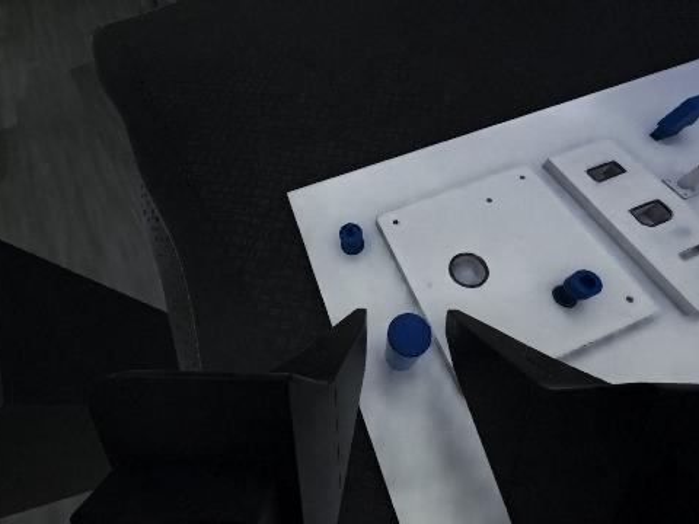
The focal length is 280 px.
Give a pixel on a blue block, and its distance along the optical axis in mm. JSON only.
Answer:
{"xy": [680, 112], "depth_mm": 175}

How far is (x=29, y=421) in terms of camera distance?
0.18m

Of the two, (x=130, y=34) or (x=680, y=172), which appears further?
(x=130, y=34)

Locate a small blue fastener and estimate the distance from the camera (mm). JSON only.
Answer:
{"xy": [573, 286], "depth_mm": 125}

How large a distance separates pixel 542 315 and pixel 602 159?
0.411 ft

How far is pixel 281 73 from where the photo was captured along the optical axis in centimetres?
28.0

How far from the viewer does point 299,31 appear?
31.4cm

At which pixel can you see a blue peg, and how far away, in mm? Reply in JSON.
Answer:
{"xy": [404, 350], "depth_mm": 98}

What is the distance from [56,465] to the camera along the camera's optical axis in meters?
0.24

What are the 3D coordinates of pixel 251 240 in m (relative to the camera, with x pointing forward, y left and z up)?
(0.193, 0.064, 0.014)

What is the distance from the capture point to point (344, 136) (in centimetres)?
23.1

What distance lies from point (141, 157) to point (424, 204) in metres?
0.26

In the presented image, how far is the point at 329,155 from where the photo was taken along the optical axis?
22.3 centimetres

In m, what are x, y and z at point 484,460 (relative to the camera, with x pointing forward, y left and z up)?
(0.120, -0.060, -0.087)

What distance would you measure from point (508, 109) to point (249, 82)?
23.9 centimetres

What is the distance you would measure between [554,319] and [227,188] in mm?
226

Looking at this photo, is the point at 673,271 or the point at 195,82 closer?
the point at 673,271

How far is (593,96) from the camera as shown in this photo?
0.22 m

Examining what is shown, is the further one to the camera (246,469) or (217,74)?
(217,74)

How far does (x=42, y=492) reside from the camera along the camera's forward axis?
25.9 cm
